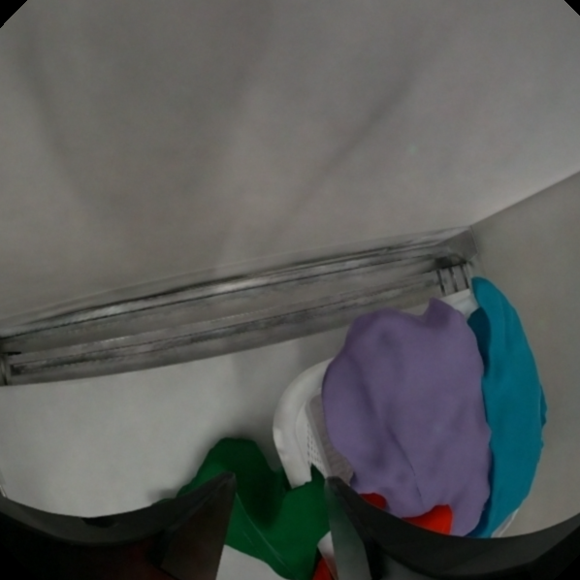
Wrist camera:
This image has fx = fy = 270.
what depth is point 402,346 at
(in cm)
It's roughly 15.5 cm from the lens.
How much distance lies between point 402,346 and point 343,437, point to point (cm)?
Around 6.7 cm.
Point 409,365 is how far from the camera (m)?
I'd say 0.152 m.
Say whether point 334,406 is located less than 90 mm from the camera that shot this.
No
